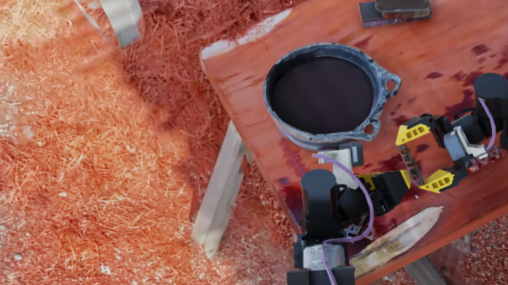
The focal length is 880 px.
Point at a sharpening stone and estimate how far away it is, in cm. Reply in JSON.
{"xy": [397, 4], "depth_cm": 190.0}
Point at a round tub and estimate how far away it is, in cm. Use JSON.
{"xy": [327, 106], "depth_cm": 175.2}
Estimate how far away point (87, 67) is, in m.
2.733
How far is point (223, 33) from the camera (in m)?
2.601
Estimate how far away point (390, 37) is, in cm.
191.4
